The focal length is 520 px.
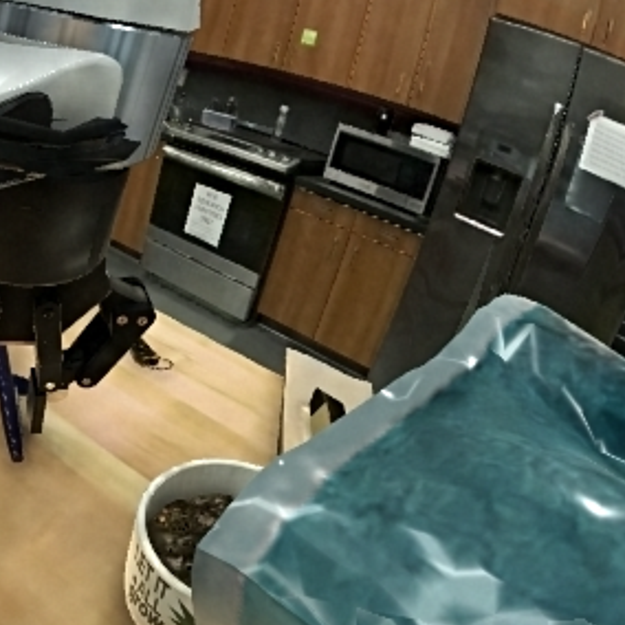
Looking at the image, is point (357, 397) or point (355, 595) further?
point (357, 397)

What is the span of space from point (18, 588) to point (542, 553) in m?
0.20

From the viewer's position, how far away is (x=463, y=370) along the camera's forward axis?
0.488 feet

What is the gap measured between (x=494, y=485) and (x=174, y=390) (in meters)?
0.28

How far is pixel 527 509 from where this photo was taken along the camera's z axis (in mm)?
94

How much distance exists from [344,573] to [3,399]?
0.25 metres

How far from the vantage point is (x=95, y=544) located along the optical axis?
0.698 ft

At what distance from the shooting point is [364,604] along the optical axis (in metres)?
0.09

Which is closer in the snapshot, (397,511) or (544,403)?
(397,511)

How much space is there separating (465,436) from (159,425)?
23.7 centimetres

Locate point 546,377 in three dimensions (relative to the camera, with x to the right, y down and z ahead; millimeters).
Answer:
(73, 20, 149)

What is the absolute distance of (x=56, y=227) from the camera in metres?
0.15

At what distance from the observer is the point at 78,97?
11.7 centimetres

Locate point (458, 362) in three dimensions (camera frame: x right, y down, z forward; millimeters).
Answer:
(45, 15, 153)

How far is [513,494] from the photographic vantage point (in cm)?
9.8

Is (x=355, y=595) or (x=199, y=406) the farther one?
(x=199, y=406)

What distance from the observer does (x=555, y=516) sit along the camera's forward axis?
0.297 ft
